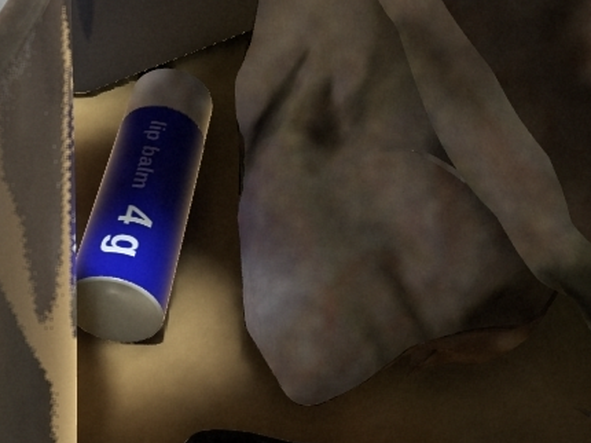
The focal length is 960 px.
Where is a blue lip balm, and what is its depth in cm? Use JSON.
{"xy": [125, 215], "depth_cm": 19.6}
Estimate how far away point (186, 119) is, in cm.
22.0
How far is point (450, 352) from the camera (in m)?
0.182
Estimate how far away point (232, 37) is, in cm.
27.5
